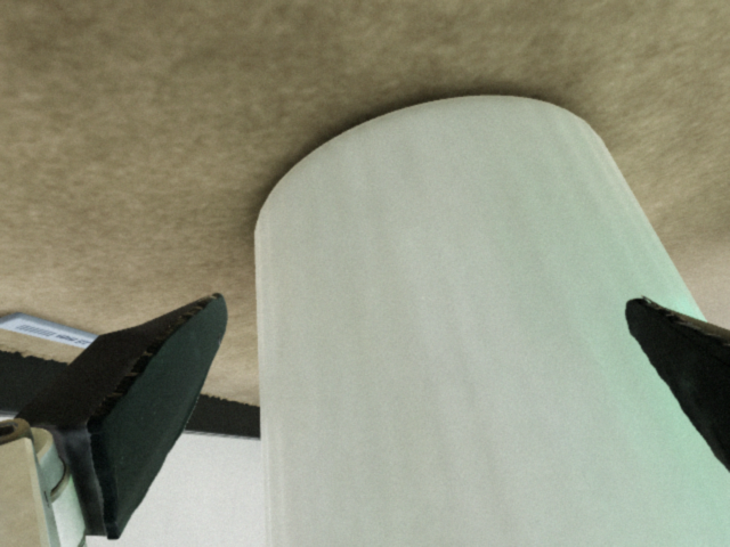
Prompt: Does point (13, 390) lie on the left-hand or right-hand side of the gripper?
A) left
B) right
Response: A

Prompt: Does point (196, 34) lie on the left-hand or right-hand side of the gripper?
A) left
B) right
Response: A

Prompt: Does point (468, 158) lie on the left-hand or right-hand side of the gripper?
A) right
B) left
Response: A

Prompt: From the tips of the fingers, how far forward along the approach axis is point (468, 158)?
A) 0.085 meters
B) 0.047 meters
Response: A

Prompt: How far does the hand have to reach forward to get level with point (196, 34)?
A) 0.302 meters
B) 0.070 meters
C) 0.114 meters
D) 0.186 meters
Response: B

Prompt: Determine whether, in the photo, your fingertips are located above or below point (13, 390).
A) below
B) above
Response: B

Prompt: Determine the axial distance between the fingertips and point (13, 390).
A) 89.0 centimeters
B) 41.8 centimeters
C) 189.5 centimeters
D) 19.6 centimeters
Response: D

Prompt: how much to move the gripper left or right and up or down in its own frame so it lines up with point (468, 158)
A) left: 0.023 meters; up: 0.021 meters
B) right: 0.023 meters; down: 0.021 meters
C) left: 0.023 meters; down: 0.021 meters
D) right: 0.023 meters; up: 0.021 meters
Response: D

